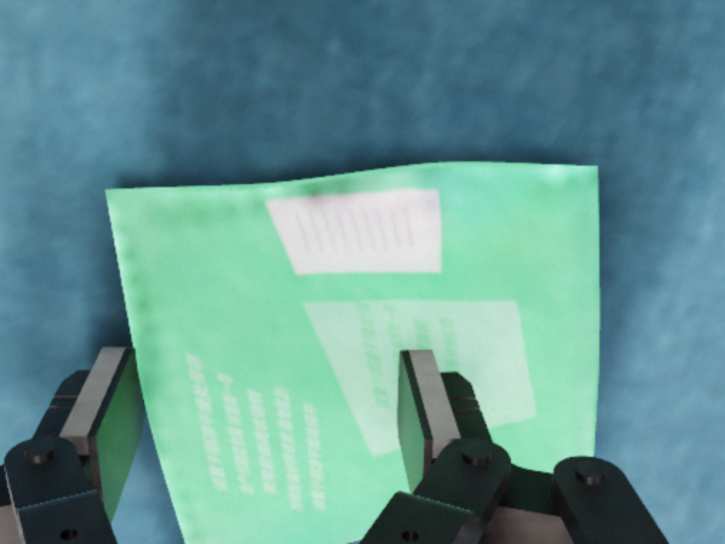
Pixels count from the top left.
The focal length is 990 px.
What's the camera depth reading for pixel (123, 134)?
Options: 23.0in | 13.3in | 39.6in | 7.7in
7.7in
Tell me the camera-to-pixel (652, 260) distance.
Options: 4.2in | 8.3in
8.3in
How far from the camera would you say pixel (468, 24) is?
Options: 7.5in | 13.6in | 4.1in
7.5in
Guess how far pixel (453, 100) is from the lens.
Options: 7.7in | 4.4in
7.7in
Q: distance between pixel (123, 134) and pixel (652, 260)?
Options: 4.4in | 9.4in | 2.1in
4.4in
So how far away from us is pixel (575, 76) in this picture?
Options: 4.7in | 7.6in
7.6in
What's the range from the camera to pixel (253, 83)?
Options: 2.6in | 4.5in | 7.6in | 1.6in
7.6in
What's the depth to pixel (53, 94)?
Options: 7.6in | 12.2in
7.6in
